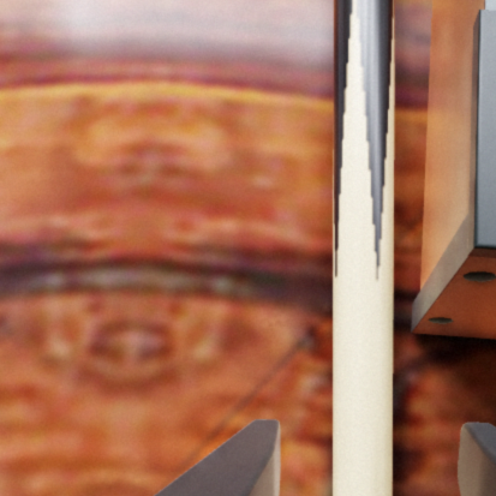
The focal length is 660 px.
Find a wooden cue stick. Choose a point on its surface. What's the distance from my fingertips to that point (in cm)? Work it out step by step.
Where the fingertips would meet: pixel (369, 452), depth ≈ 10.9 cm
Wooden cue stick: pixel (356, 13), depth ≈ 16.8 cm
Ahead = object depth − fingertip depth = 16.8 − 10.9 = 5.9 cm
Right of the fingertips ≈ 0.1 cm
Down from the fingertips ≈ -9.8 cm
Straight-line distance = √(ahead² + right² + down²) = √(5.9² + 0.1² + (-9.8)²) = 11.4 cm
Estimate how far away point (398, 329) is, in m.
0.17
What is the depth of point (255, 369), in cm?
16.3
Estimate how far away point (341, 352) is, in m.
0.15
